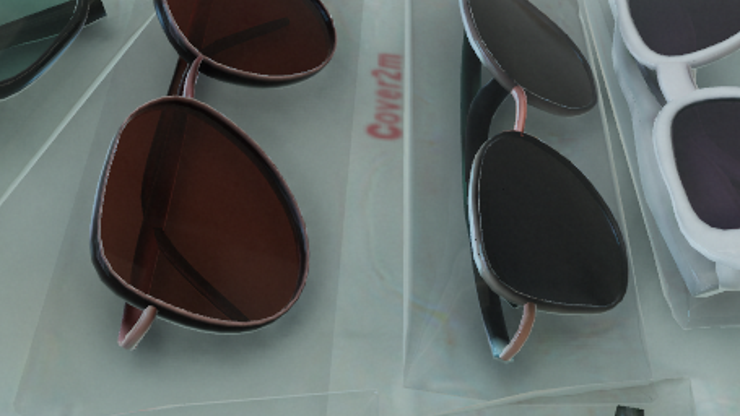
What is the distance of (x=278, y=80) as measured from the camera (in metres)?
0.273

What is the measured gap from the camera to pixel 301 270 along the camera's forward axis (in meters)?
0.248

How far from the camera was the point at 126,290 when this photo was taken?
21.6 cm

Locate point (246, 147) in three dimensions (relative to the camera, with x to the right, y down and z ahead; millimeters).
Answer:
(-33, -16, 257)

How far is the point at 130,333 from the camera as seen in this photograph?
221 mm

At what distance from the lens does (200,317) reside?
22.3cm

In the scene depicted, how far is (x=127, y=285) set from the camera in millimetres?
216

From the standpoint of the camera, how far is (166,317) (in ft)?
0.726

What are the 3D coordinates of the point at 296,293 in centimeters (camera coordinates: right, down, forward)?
(-1.9, 2.2, 24.3)

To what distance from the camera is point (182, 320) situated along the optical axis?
8.74 inches

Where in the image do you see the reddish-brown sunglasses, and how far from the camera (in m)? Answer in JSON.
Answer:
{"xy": [189, 262], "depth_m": 0.229}
